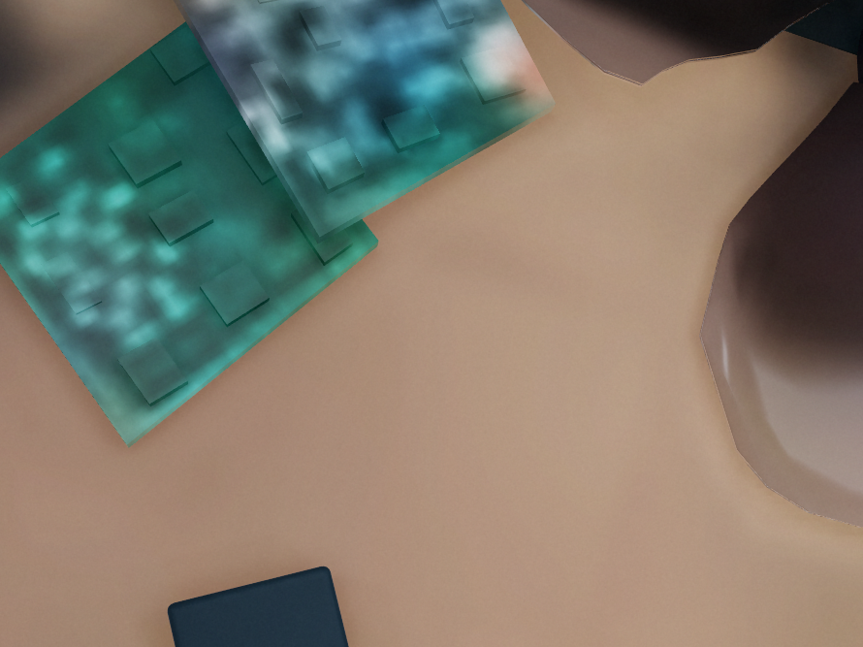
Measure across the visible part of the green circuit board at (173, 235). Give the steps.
Physical span: about 3.9 cm
Opposite edges: (75, 102), (254, 346)
Span in the image = sqrt((254 - 75)^2 + (346 - 102)^2) = 303 px
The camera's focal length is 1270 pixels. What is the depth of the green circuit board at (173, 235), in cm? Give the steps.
Depth = focal length * physical span / span in the image = 1270 * 3.9 / 303 = 16.3 cm
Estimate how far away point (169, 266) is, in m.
0.17
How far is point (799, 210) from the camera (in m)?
0.19
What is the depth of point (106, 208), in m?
0.16
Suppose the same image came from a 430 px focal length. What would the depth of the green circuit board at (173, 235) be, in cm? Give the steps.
Depth = focal length * physical span / span in the image = 430 * 3.9 / 303 = 5.5 cm
